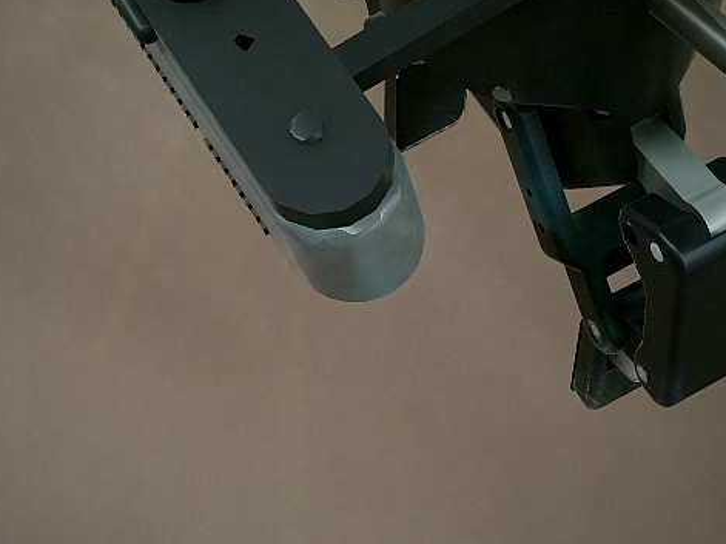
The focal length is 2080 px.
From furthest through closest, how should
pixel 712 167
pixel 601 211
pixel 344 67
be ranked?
1. pixel 601 211
2. pixel 712 167
3. pixel 344 67

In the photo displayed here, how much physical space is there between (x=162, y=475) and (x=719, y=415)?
0.228 metres

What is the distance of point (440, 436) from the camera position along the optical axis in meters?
0.849

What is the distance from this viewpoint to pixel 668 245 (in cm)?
41.9

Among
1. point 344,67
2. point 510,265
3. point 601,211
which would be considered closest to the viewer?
point 344,67

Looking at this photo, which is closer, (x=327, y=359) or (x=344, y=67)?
(x=344, y=67)

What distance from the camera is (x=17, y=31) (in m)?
0.953

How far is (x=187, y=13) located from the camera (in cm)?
37.3

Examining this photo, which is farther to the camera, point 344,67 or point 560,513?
point 560,513

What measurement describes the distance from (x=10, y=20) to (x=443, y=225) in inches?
8.90

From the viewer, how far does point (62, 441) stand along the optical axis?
0.853m

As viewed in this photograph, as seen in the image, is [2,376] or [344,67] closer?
[344,67]

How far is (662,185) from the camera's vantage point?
0.432 m

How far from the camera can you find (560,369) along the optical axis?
0.862 m

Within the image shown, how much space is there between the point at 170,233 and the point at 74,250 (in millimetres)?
42

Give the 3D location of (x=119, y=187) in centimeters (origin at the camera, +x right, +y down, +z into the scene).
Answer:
(-10.6, -3.7, 91.1)

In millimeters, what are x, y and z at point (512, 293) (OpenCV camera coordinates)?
(63, 9, 880)

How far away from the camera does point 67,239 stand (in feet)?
2.950

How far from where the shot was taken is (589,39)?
401 millimetres

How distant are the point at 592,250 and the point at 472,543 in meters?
0.380

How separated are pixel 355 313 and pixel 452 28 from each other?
51.3 centimetres

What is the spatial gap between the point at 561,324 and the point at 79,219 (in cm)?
21.3

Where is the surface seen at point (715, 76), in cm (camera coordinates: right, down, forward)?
(15.8, -8.8, 93.1)
